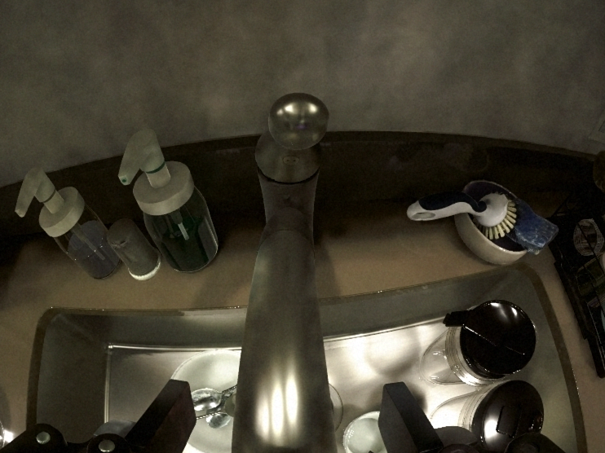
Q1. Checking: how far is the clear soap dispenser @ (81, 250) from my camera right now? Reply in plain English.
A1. 24.1 centimetres from the camera.

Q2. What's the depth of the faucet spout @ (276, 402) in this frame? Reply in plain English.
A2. Approximately 7.6 centimetres.

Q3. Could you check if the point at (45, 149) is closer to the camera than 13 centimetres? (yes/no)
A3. no

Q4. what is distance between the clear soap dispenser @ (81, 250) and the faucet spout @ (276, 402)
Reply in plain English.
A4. Roughly 29.0 centimetres.

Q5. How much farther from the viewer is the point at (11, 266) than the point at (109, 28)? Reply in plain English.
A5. About 12.4 centimetres further away.

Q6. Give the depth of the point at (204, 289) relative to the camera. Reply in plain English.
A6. That's 29.5 centimetres.

